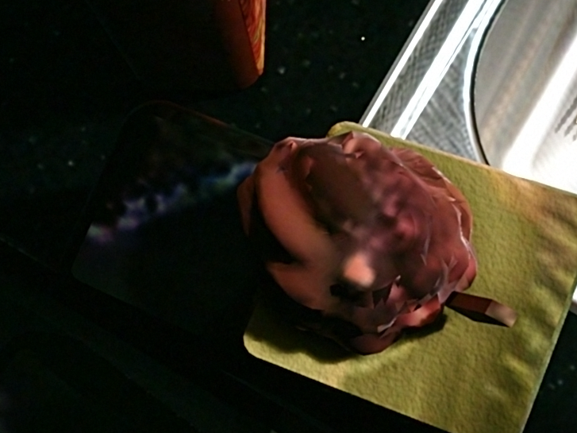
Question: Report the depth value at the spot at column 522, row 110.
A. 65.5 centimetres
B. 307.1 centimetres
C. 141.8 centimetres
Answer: A

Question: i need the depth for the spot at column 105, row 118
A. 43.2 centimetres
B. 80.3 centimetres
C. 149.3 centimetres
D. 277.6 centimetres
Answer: A

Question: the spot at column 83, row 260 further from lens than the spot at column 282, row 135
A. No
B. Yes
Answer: A

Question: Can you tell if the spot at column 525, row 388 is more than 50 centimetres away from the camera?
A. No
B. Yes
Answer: A

